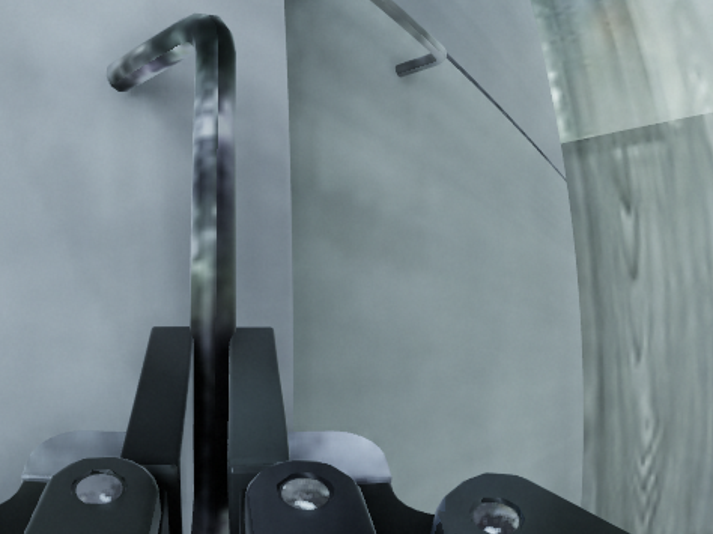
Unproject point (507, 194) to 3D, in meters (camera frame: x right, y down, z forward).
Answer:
(0.121, -0.056, 0.465)

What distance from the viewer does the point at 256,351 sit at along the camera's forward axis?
0.088 metres

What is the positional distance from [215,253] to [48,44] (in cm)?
6.1

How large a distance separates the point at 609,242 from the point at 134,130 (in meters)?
0.726

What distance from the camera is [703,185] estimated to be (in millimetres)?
678

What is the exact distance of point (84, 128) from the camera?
0.111 meters

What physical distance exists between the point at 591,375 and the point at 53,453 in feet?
2.490

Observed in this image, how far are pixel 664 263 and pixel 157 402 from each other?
29.60 inches

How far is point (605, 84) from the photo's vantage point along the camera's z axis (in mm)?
762

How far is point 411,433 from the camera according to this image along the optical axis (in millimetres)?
287

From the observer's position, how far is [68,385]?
10.1 cm

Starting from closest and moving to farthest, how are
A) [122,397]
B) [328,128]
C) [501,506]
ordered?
[501,506] < [122,397] < [328,128]

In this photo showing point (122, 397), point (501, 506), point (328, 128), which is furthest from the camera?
point (328, 128)

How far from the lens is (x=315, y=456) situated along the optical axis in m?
0.069

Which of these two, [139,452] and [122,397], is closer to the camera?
[139,452]

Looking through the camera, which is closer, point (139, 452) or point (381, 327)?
point (139, 452)

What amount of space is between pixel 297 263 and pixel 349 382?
57 millimetres

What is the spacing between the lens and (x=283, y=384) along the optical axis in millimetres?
154

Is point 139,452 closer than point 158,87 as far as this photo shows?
Yes

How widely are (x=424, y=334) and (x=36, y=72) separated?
0.240 m

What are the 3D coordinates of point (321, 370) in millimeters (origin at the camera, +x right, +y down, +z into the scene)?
(-13, 40, 230)

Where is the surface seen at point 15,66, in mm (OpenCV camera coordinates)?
(-65, -40, 98)

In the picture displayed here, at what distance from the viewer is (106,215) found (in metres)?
0.114
